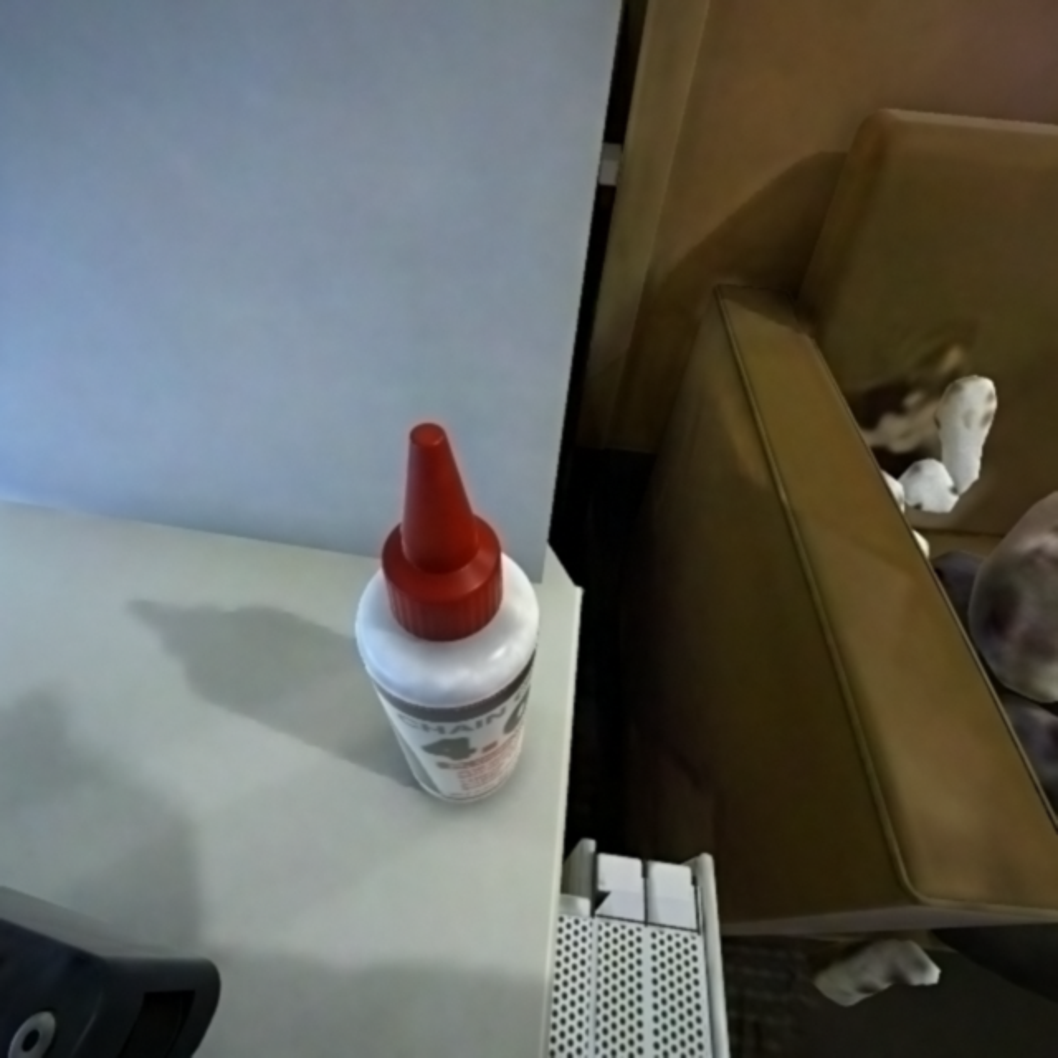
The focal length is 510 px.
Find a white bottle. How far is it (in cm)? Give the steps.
Position in the image: (463, 696)
Edge pixels: (376, 692), (532, 670)
Size in the image = sqrt((532 - 376)^2 + (692 - 670)^2) = 158 px
Physical size: about 3.5 cm
Distance from the camera = focal length * physical size / size in the image = 510 * 3.5 / 158 = 11.3 cm
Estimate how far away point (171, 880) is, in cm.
16.2
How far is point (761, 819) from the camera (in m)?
0.398
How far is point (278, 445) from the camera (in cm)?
19.3
